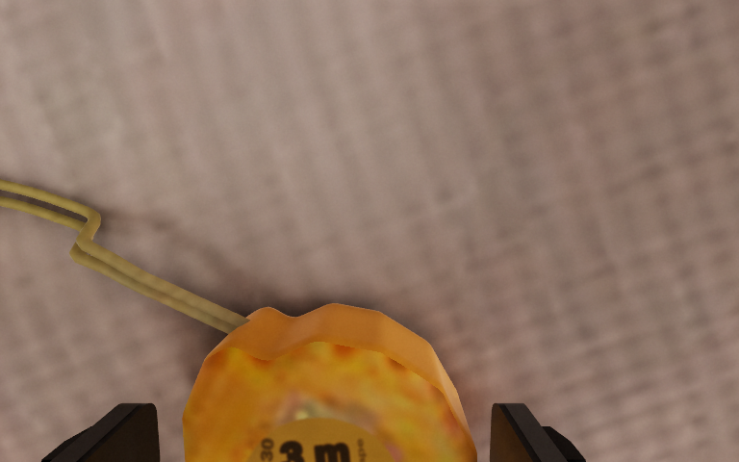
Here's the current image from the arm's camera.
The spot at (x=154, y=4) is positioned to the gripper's left.
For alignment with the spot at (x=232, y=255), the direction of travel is left.
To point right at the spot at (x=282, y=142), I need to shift 1.4 cm to the left and 7.6 cm up.
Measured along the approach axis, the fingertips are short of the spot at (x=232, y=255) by 1.4 cm.
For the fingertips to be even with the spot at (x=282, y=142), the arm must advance 1.4 cm.
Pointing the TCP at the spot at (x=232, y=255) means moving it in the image up.
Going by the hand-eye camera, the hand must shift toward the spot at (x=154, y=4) up.
